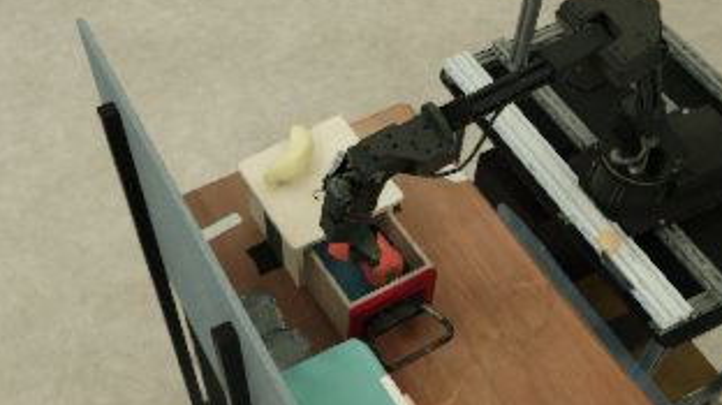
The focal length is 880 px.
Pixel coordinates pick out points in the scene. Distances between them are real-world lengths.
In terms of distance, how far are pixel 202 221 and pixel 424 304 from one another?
0.317 m

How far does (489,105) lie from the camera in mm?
846

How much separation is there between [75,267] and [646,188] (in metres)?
1.235

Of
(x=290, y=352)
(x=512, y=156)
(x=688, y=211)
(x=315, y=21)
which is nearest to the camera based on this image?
(x=290, y=352)

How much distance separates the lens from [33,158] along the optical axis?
6.667 ft

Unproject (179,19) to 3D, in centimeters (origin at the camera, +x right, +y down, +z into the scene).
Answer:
(-48.5, -48.7, 232.1)

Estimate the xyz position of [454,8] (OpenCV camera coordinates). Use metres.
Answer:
(0.242, -0.511, 2.364)

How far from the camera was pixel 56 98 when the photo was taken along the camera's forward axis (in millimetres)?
2146

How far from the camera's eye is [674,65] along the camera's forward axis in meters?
1.370

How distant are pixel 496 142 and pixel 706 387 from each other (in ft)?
2.126

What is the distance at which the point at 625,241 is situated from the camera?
1.134m

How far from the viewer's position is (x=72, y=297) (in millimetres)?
1815

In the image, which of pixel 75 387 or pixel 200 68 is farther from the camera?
pixel 200 68

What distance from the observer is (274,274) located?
3.594 ft

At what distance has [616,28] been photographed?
34.24 inches

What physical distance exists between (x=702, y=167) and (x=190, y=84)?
1.364 metres

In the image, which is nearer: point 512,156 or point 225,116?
point 512,156

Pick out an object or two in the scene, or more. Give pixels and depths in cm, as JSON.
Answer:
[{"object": "sliding drawer", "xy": [399, 311], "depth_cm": 101.3}, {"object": "yellow banana toy", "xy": [301, 158], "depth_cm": 104.1}]
